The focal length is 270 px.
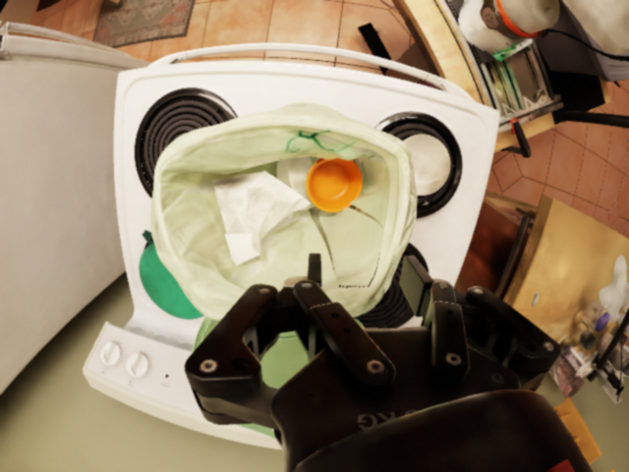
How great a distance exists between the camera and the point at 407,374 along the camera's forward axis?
0.073 metres

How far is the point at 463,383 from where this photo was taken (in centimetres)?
6.7

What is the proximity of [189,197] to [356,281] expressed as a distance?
0.219 metres

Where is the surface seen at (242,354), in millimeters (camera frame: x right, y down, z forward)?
(-22, 37, 77)

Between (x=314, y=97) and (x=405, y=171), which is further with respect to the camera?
(x=314, y=97)

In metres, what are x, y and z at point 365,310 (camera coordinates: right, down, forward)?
(0.052, 0.076, 0.268)

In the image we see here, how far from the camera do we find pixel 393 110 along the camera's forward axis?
40.6 centimetres

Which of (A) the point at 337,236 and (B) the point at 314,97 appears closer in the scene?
(A) the point at 337,236

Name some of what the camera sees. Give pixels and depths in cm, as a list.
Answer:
- large crumpled paper [257,202]: 33.1 cm
- oven door [170,60]: 42.9 cm
- stove knob [111,349]: 41.4 cm
- small orange dish [338,187]: 37.1 cm
- large coil stove burner [183,128]: 42.0 cm
- fridge door [105,54]: 48.5 cm

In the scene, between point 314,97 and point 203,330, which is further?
point 314,97

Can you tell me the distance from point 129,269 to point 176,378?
11.48 inches

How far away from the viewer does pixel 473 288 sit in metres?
0.118

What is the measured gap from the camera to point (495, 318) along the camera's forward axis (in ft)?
0.324

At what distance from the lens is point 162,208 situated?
0.264 metres

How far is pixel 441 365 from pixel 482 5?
0.644 m

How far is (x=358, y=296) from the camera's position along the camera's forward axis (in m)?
0.268

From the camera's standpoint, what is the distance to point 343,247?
0.302m

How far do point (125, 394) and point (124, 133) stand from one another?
0.525 metres
